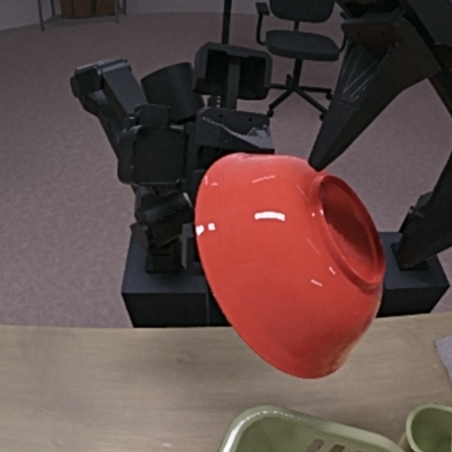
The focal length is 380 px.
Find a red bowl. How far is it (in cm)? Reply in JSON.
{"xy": [292, 274], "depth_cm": 17.4}
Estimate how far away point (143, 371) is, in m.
0.495
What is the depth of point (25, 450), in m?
0.383
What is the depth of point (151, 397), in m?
0.473
